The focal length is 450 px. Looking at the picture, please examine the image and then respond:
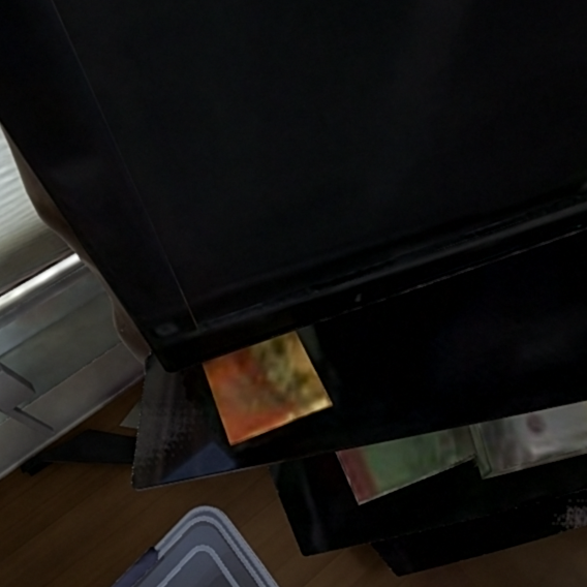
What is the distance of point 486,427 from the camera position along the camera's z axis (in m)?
0.64

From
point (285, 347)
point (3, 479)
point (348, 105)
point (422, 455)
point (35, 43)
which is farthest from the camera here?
point (3, 479)

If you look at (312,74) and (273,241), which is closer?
(312,74)

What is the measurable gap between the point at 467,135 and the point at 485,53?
71 mm

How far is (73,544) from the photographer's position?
0.95 metres

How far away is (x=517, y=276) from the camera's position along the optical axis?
23.66 inches

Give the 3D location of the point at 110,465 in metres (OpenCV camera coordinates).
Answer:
(-0.456, 0.427, 1.054)

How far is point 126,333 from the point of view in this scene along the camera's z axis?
27.79 inches

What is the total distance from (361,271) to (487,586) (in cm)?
76.4

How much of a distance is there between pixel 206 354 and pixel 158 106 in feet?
0.96

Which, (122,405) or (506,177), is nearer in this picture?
(506,177)

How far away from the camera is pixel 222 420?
510mm

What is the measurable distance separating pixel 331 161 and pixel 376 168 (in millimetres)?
48

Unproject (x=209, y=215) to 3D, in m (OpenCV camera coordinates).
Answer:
(-0.070, -0.064, 0.371)

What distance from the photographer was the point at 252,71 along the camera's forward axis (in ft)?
0.97

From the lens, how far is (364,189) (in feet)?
1.36

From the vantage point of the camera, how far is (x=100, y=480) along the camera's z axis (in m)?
1.03

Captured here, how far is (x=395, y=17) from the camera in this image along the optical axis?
0.31 meters

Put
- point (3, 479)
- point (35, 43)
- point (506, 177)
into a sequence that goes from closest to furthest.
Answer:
1. point (35, 43)
2. point (506, 177)
3. point (3, 479)

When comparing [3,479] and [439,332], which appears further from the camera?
[3,479]

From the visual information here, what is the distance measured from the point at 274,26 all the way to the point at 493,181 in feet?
0.95

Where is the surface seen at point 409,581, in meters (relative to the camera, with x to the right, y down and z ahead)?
(0.233, 0.580, 0.877)

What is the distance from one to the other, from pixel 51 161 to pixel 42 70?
0.181 ft
